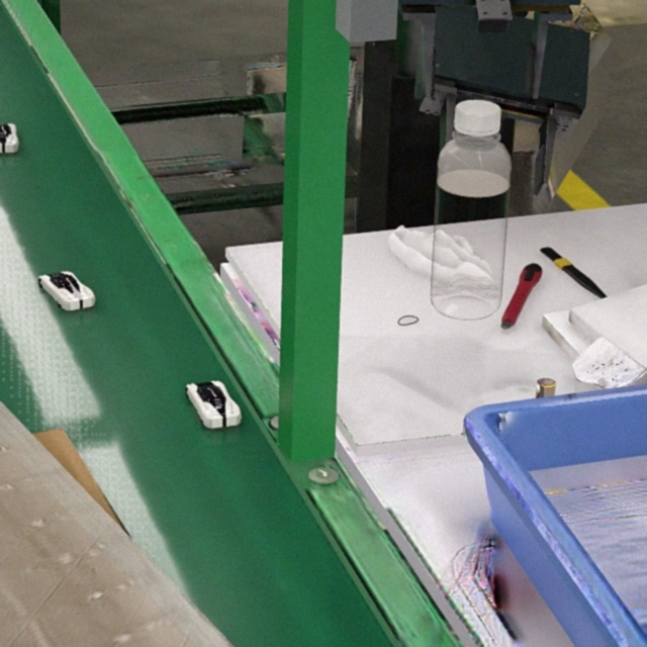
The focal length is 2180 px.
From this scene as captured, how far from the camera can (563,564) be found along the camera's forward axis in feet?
4.67

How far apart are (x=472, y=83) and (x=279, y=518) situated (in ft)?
1.65

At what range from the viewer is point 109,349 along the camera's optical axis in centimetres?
189.6

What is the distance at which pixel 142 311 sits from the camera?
1.97 metres

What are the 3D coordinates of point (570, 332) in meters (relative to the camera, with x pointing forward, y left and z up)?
(1.845, -0.209, -0.007)

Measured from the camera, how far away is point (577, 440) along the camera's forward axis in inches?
63.92

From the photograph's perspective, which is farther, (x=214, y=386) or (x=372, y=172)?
(x=372, y=172)

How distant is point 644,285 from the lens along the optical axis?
1897 millimetres

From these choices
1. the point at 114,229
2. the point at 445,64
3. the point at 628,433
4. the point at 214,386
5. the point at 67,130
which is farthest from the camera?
the point at 67,130

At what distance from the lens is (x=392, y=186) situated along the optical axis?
2340mm

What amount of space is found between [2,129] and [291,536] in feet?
2.72

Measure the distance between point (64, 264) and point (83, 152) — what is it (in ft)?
0.93

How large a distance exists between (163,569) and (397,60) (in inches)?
34.23

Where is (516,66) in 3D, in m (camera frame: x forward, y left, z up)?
(1.972, -0.174, 0.233)

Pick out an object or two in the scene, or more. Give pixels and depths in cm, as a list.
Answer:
- toy car (61, 288): 197.0 cm
- clear plastic bottle (471, 258): 186.2 cm

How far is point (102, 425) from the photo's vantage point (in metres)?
1.77

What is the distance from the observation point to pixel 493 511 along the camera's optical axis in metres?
1.60

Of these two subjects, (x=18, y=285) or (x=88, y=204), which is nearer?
(x=18, y=285)
